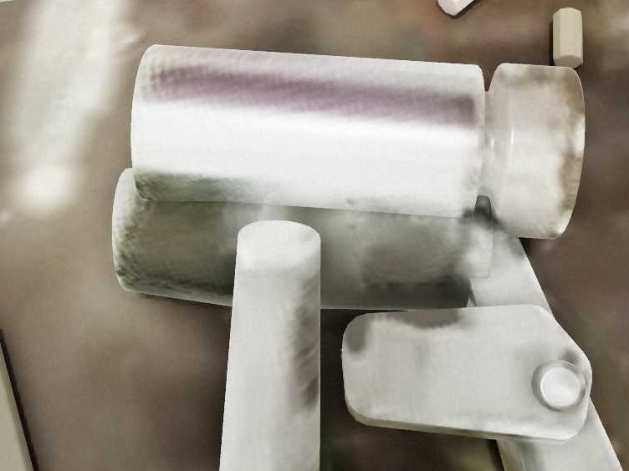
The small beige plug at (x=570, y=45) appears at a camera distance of 15.1 cm.
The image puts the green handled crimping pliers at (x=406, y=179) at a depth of 11.3 cm.
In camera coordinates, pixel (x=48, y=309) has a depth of 13.6 cm.
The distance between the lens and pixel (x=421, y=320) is 11.1 cm.
